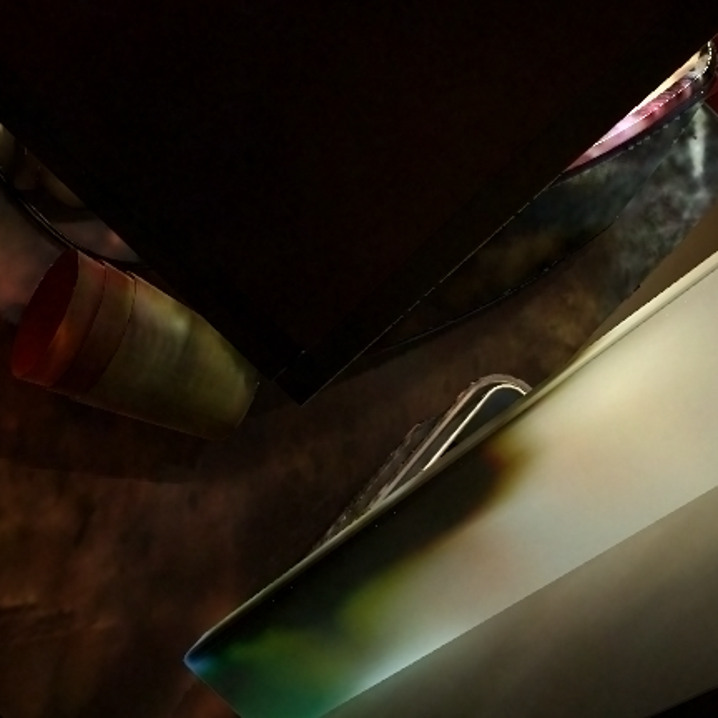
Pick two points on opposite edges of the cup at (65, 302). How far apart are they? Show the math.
Physical size ≈ 7.4 cm
Opposite edges: (27, 380), (88, 257)
Size in the image = sqrt((88 - 27)^2 + (380 - 257)^2) = 137 px
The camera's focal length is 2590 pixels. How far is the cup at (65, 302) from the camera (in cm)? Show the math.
Depth = focal length * physical size / size in the image = 2590 * 7.4 / 137 = 139.9 cm
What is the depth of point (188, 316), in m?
1.42
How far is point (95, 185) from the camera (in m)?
0.91
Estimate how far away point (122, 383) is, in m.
1.39
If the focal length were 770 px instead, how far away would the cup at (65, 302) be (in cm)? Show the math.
Depth = focal length * physical size / size in the image = 770 * 7.4 / 137 = 41.6 cm
